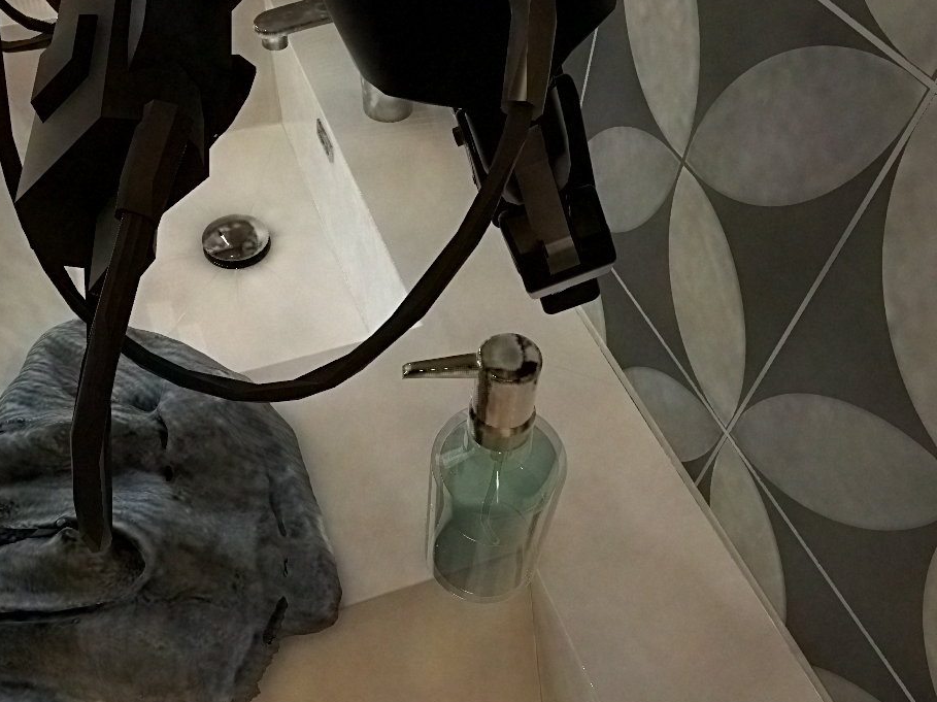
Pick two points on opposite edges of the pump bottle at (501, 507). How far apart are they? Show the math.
Real size ≈ 6.7 cm
Opposite edges: (427, 501), (554, 512)
Apparent size = √((554 - 427)² + (512 - 501)²) = 127 px
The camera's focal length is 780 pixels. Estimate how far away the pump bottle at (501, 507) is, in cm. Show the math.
Distance = focal length · real size / apparent size = 780 · 6.7 / 127 = 41.1 cm
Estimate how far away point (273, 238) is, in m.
0.839
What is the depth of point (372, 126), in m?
0.745
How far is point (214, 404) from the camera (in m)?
0.458
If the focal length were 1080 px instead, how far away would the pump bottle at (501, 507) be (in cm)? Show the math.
Distance = focal length · real size / apparent size = 1080 · 6.7 / 127 = 57.0 cm
